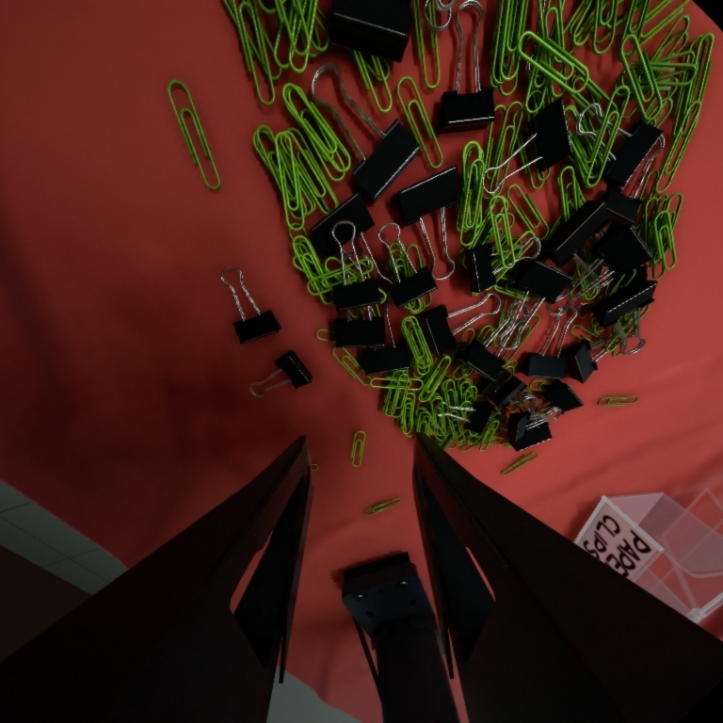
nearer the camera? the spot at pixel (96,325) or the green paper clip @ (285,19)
The green paper clip @ (285,19).

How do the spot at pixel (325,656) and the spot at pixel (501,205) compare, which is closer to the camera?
The spot at pixel (501,205).

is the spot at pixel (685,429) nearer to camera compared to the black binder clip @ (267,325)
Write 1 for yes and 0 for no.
0

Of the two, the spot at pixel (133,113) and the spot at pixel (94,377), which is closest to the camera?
The spot at pixel (133,113).

